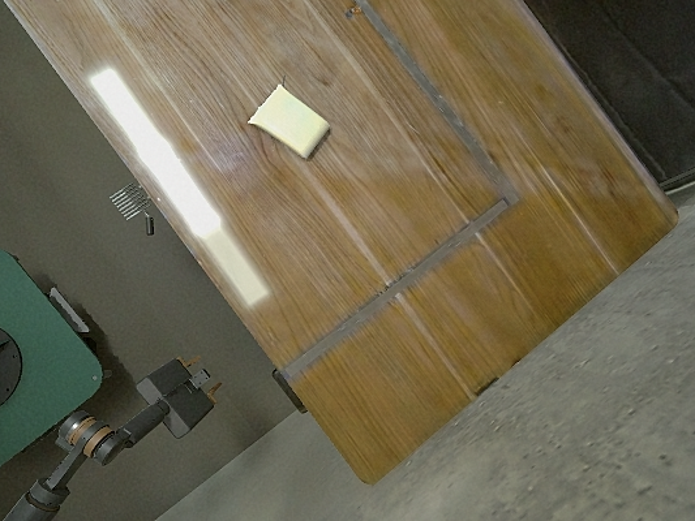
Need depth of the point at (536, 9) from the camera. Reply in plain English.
Close to 31 inches.
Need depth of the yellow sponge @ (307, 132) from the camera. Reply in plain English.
Close to 27 inches.
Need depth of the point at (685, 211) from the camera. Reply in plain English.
Close to 32 inches.
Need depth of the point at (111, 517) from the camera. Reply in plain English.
Close to 56 inches.
